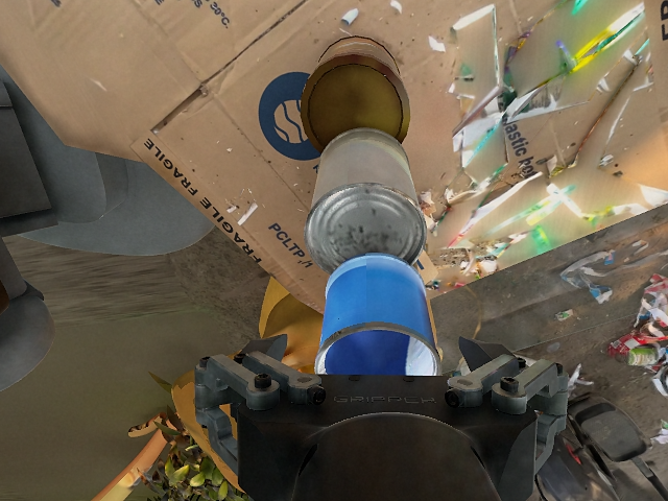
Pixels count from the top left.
I want the one farther from the camera, the brown can at (376, 88) or the spot at (621, 194).

The spot at (621, 194)

Estimate the distance from the camera to the bare grey can at (387, 206). Use centimeters.

20.9 cm

Estimate depth: the red white scraps at (665, 340). Use centimeters.

117.0 cm

Depth reading at the spot at (234, 452), in centimeters?

13.0 cm

Compare the depth of the spot at (277, 443) and the spot at (648, 14); which is closer to the camera?

The spot at (277, 443)

Which is nearest the camera out of the spot at (40, 301) and the spot at (335, 115)?

The spot at (335, 115)

Estimate depth: the spot at (375, 387). Use centimeters.

12.5 cm

Distance from the red white scraps at (665, 340) to the brown can at (376, 88), in centimeters?

149.4 cm

